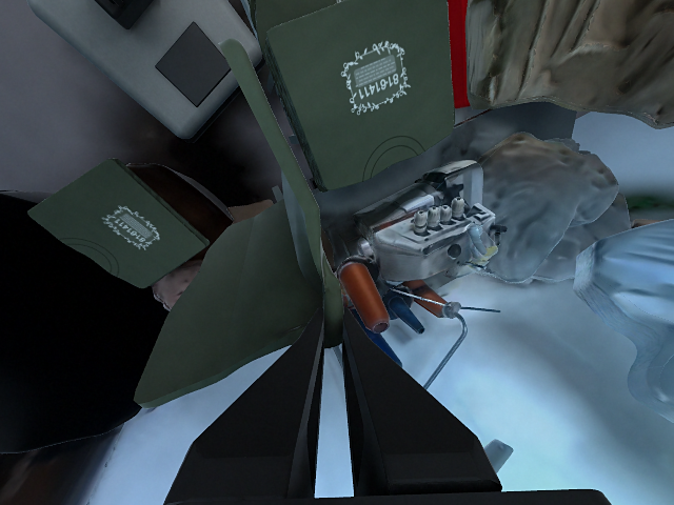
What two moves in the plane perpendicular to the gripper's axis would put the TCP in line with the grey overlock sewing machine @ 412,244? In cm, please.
right by 16.4cm, down by 10.5cm
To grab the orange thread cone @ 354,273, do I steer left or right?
right
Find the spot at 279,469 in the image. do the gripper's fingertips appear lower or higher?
higher
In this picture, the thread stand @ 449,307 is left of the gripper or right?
right
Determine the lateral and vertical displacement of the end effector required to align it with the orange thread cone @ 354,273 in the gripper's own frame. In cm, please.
right by 5.2cm, down by 19.3cm
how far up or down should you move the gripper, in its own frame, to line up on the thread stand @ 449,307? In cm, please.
down by 22.2cm
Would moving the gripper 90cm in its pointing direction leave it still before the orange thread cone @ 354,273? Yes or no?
no
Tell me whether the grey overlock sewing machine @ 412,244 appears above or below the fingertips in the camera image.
above
